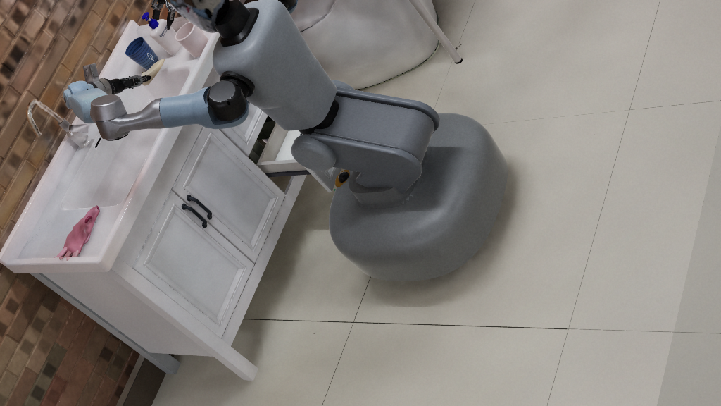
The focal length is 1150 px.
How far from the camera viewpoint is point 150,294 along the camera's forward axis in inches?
141.60

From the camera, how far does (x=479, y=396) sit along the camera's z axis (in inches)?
132.27

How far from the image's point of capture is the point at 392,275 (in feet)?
12.100

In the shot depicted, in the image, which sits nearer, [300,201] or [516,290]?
[516,290]

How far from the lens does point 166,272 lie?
12.011 ft

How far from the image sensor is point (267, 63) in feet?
10.667

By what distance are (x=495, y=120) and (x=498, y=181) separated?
429 mm

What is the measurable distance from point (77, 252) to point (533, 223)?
1.426 meters

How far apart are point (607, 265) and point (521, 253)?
312mm

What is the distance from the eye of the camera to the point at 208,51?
3.780 m

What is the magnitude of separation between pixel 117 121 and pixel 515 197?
1.306 metres

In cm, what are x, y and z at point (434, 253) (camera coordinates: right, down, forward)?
(22.9, 15.5, 353.0)

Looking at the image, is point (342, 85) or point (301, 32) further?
point (301, 32)

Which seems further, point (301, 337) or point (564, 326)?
point (301, 337)

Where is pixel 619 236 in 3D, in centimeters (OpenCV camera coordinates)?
(77.2, 10.0, 341.5)

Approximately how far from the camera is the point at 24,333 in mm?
3785

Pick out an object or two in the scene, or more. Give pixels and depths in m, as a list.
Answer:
- blue cup (142, 51): 3.922 m
- white pump bottle (165, 37): 3.893 m
- pink glove (82, 235): 3.552 m
- white sink cabinet (106, 173): 3.924 m

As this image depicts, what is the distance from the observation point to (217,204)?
12.611ft
